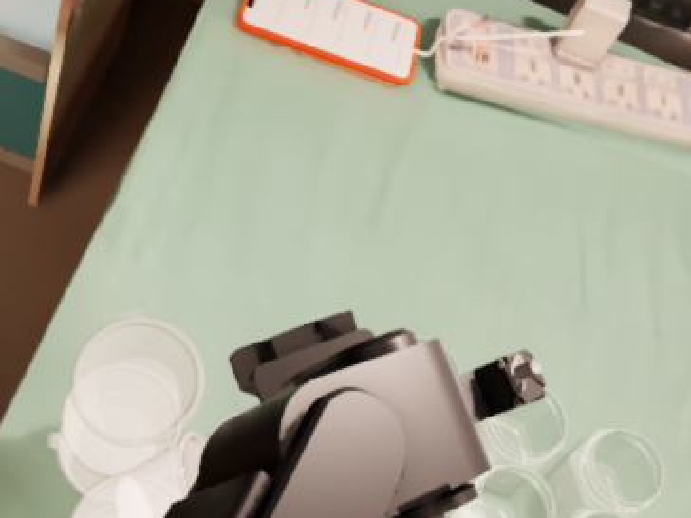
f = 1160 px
More than 0.03 m wide: is that true of the cup at (156, 382)?
yes
Which one is closer up, the phone at (335, 33) or the cup at (156, 382)?
the cup
